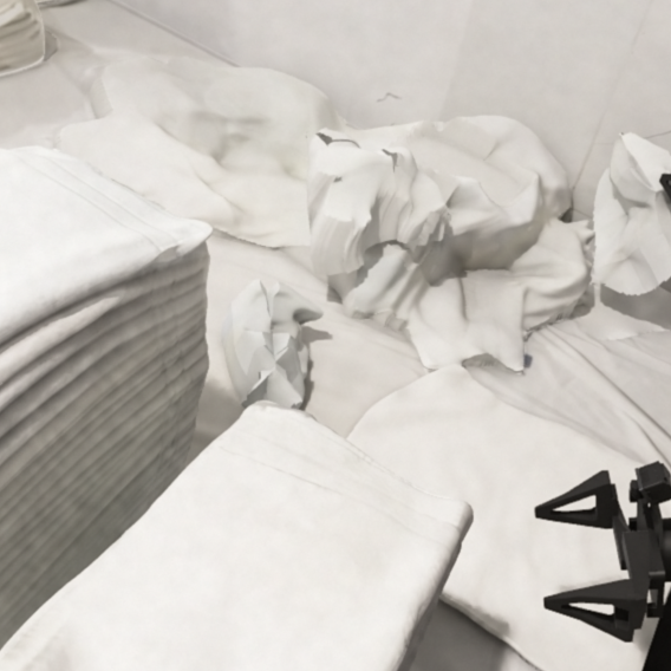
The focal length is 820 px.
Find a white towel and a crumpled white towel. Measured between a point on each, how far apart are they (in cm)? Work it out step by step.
White towel: pixel (629, 215), depth ≈ 135.8 cm
Crumpled white towel: pixel (341, 204), depth ≈ 115.8 cm
Offset in the image plane ≈ 47.2 cm
Depth offset = 135.8 - 115.8 = 20.0 cm
Total distance = sqrt(offset in the image plane^2 + depth offset^2) = sqrt(47.2^2 + 20.0^2) = 51.3 cm
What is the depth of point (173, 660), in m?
0.507
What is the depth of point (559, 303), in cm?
133.7
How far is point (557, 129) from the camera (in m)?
1.513
